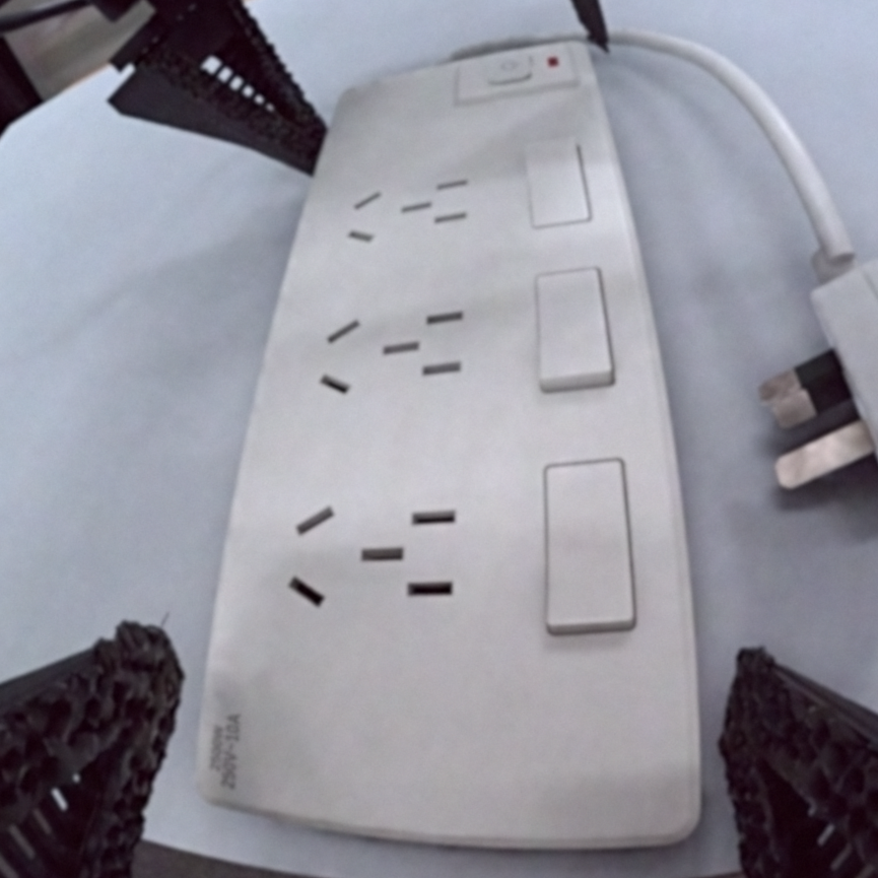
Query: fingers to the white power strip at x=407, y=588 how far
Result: The gap between the jaw tips and the white power strip at x=407, y=588 is about 1.9 centimetres.
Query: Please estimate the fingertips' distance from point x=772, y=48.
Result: The gap between the jaw tips and point x=772, y=48 is about 24.9 centimetres.
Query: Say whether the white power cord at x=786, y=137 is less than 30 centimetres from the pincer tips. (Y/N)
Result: Y
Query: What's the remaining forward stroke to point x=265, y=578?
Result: Moving straight along its axis, the tool tip reaches the level of point x=265, y=578 after 2.1 centimetres.
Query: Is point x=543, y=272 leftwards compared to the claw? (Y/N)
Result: N
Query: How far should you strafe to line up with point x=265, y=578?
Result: The lateral offset of point x=265, y=578 from the gripper fingertips is 3.5 centimetres to the left.
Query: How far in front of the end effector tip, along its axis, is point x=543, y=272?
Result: Depth-wise, along the approach, point x=543, y=272 lies in front of the fingers by 6.0 centimetres.
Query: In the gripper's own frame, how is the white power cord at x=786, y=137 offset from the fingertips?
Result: The fingertips will meet the white power cord at x=786, y=137 after a gripper-frame move of 7.6 centimetres to the right, 9.0 centimetres up and 6.4 centimetres forward.
